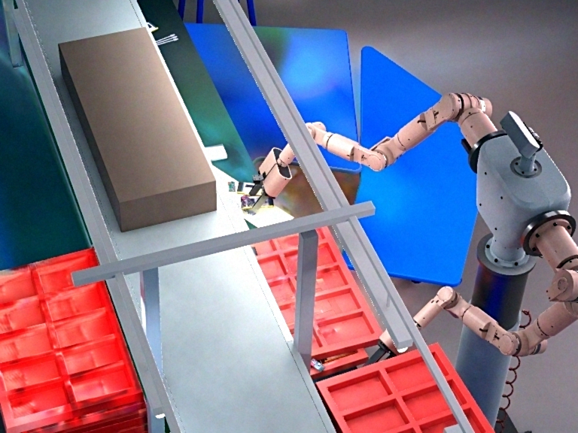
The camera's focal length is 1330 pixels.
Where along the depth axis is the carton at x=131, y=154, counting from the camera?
Roughly 4.01 m.
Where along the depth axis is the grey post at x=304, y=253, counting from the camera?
Roughly 3.36 m.
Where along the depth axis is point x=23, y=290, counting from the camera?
Roughly 4.09 m.
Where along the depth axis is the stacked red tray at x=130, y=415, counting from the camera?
Roughly 3.86 m.
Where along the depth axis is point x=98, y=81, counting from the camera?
Roughly 4.24 m.
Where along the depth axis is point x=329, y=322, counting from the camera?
Roughly 4.26 m.
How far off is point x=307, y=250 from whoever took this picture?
I'd say 3.35 m.
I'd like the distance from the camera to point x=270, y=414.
3.51 m or so.
